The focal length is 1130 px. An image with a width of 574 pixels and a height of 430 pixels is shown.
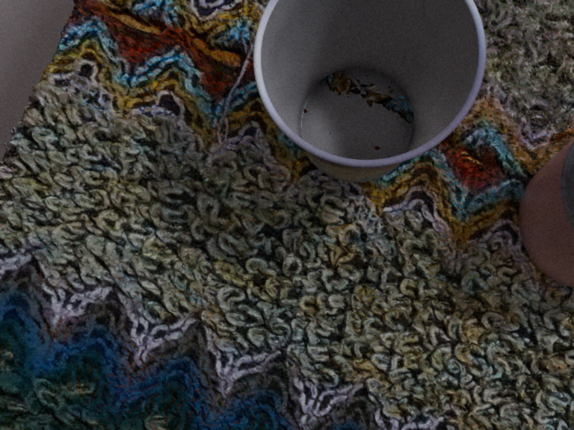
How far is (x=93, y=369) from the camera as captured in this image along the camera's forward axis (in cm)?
53.4

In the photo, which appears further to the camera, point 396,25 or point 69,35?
point 69,35

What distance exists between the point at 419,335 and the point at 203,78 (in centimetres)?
16.2

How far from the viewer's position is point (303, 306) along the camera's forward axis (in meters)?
0.532

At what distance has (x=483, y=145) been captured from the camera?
0.542 meters

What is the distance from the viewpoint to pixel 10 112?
126.9 cm

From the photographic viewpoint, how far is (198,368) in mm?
534

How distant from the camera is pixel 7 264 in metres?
0.542

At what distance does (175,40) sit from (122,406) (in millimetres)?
178

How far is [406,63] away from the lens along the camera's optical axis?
1.704 ft

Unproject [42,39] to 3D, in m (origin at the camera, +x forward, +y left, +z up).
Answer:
(1.281, 0.275, 0.198)

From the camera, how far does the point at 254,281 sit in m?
0.538

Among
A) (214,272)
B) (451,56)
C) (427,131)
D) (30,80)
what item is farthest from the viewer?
(30,80)

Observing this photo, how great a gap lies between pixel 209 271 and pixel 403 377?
0.340 ft

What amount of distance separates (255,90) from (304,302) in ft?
0.349

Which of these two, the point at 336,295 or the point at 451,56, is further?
the point at 336,295

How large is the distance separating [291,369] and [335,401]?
25 mm

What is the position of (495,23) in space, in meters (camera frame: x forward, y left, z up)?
(0.555, -0.102, 0.094)

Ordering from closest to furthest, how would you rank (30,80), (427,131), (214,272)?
(427,131)
(214,272)
(30,80)

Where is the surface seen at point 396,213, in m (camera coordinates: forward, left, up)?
(0.543, -0.052, 0.001)

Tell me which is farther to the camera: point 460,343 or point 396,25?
point 460,343

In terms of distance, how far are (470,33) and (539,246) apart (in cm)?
12.0

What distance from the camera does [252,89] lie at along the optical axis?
552mm
